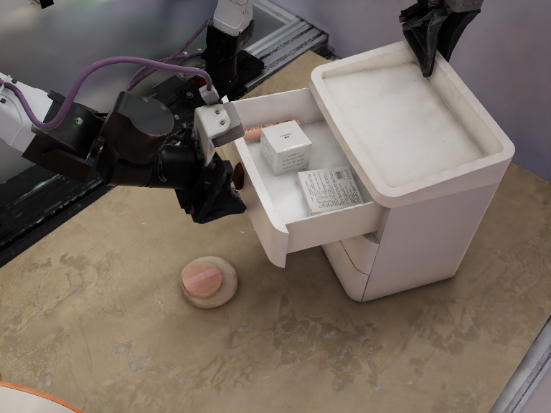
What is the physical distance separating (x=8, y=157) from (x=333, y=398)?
70.5 cm

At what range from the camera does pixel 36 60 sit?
1306mm

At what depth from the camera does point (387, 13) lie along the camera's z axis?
128.5 centimetres

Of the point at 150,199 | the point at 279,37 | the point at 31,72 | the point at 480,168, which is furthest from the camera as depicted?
the point at 279,37

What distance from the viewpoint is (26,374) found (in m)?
0.882

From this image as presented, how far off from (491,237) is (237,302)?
454 millimetres

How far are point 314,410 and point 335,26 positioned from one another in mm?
867

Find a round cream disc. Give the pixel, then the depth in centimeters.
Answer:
[231, 281], 98.4 centimeters

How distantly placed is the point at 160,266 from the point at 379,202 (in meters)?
0.387

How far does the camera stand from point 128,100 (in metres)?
0.711

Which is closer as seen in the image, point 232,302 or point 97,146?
point 97,146

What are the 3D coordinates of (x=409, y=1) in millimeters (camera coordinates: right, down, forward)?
(260, -399, 1234)

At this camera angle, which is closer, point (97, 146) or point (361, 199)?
point (97, 146)

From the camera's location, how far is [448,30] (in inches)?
36.41

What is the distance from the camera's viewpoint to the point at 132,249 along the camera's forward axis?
102.8cm

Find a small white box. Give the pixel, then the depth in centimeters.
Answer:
[286,148], 90.0 centimeters

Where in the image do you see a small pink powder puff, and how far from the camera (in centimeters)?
(199, 285), 96.6 centimeters

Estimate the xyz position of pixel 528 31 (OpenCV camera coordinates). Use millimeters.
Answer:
(438, -304, 1097)

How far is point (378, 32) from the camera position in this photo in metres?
1.329

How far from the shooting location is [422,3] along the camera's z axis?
2.905ft
